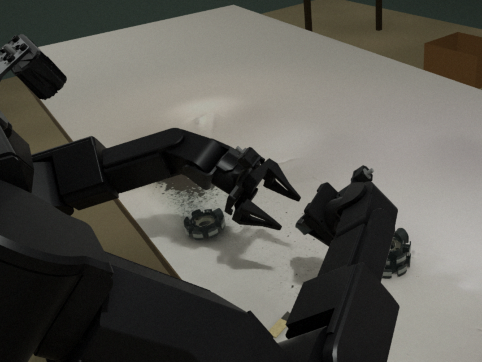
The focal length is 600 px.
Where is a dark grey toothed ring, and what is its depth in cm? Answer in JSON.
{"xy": [211, 231], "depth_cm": 120.6}
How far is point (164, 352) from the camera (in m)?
0.474
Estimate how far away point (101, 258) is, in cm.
43.4
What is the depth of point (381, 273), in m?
0.761
